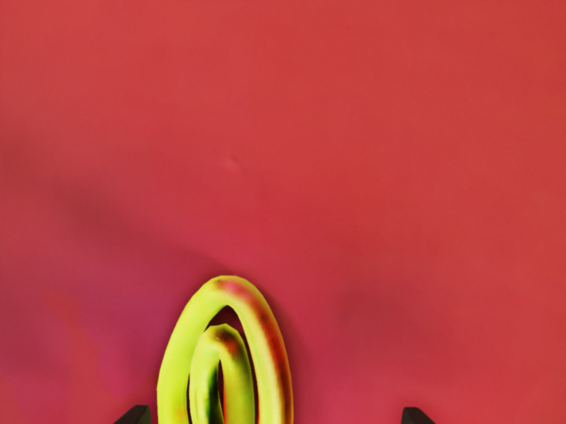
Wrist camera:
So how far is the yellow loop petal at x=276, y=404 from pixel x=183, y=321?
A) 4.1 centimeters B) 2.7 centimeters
B
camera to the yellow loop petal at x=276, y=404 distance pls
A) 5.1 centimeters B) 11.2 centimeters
B
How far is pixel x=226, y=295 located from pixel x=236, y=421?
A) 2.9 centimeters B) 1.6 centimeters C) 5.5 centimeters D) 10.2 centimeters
A
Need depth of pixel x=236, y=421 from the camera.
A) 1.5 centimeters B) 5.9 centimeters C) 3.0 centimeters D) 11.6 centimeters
D
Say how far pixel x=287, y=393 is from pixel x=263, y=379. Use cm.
0.6 centimeters.
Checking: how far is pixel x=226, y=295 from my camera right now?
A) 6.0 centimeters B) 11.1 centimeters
B
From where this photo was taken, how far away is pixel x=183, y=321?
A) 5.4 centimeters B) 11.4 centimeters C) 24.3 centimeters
B
